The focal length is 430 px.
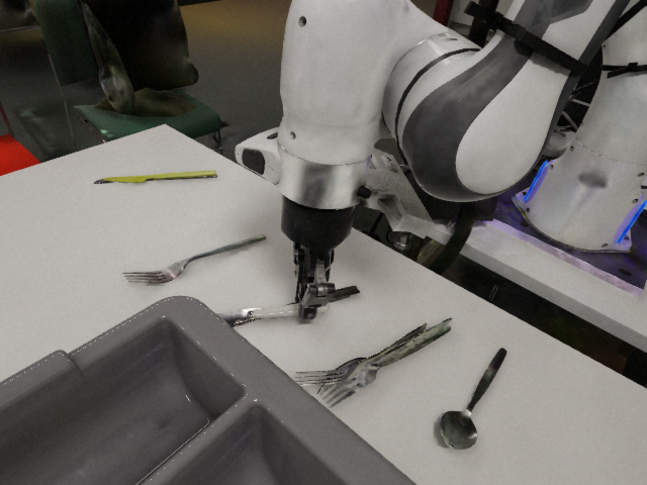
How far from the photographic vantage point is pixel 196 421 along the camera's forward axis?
422 millimetres

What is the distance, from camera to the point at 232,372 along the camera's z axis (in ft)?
1.178

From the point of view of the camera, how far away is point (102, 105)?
1510 millimetres

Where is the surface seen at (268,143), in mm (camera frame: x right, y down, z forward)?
(-52, -93, 405)

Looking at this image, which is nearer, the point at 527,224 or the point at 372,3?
the point at 372,3

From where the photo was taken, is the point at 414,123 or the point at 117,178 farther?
the point at 117,178

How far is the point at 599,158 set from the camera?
59.6 centimetres

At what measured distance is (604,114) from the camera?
57.9cm

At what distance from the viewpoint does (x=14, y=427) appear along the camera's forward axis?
1.055 feet

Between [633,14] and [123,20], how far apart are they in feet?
5.185

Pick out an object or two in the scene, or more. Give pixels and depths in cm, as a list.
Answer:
- silver fork [172, 273]: 57.1 cm
- utensil [281, 310]: 52.7 cm
- yellow green knife [192, 174]: 75.3 cm
- large silver spoon [451, 427]: 44.5 cm

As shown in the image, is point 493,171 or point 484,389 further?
point 484,389

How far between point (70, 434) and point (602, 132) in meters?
0.706

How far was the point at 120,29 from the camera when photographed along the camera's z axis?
1.451m

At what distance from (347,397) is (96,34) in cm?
138.8

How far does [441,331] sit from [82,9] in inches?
58.94

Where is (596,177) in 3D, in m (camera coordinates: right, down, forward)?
(0.387, -0.092, 0.609)

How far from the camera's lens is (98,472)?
37.4 centimetres
